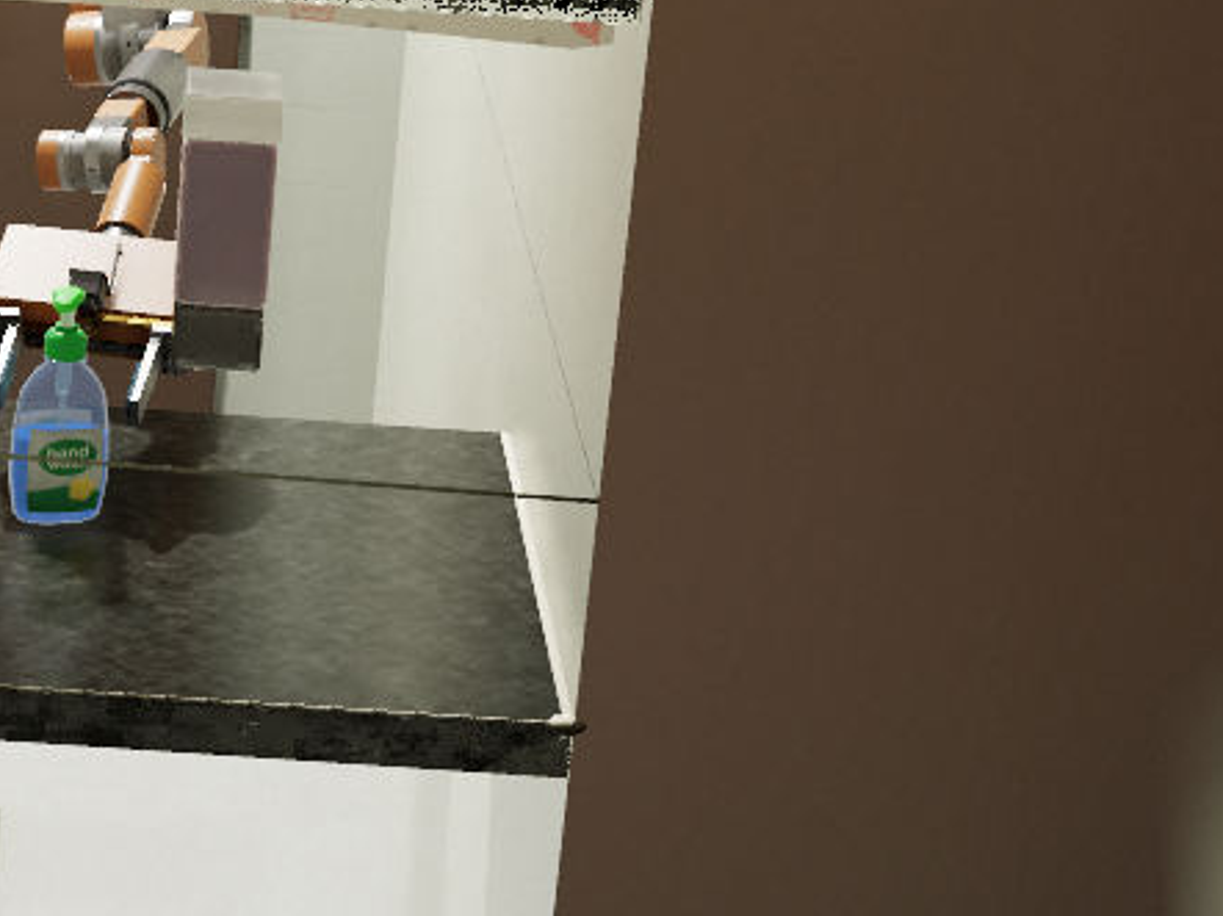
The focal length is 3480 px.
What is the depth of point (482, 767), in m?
2.170
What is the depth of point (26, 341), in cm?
250.1
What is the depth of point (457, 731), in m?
2.155
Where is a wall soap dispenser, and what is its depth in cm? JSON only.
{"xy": [214, 267], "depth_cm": 206.5}
